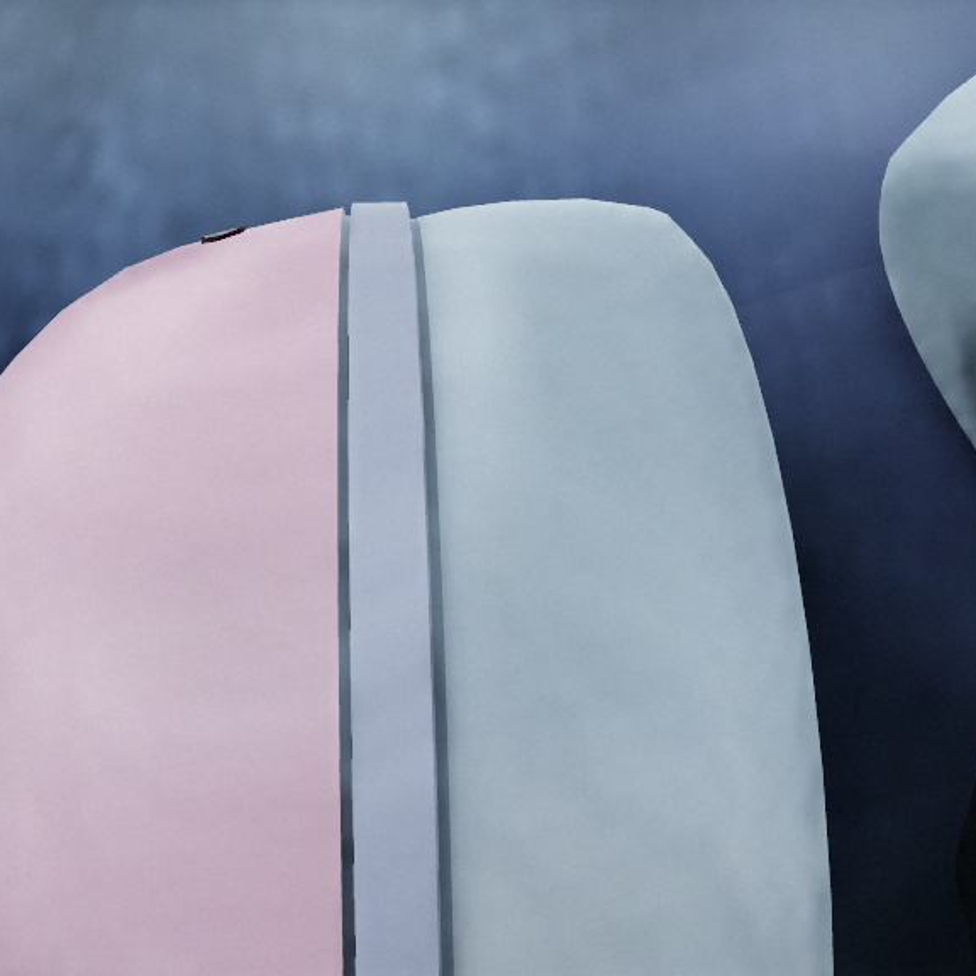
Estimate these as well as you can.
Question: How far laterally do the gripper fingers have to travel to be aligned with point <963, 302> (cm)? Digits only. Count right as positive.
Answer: 4.4

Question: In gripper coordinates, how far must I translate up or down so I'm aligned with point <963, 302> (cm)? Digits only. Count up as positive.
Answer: 3.7

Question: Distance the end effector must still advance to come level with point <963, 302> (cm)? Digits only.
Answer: 2.0

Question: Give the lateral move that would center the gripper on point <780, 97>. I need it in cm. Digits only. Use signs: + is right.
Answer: 3.9

